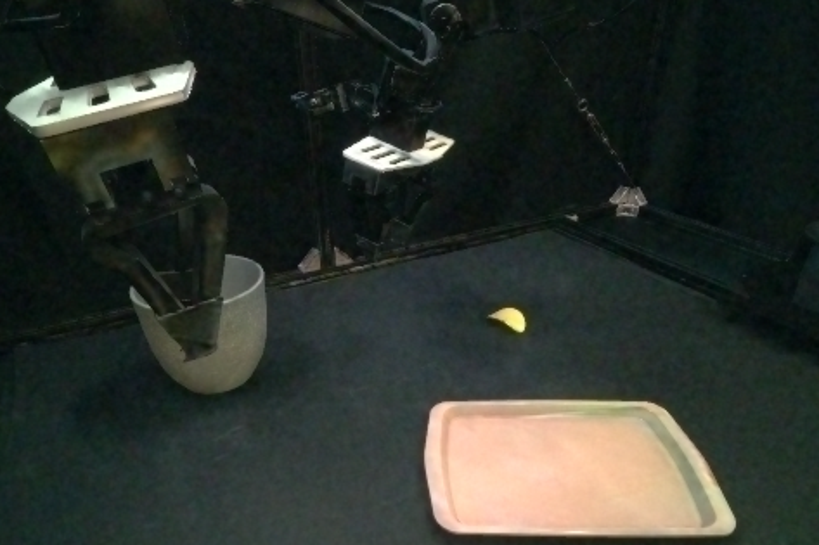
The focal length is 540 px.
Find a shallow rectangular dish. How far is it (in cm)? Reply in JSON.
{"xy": [632, 459], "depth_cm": 45.7}
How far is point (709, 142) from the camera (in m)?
0.88
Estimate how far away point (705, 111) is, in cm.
86.4
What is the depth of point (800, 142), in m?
0.78
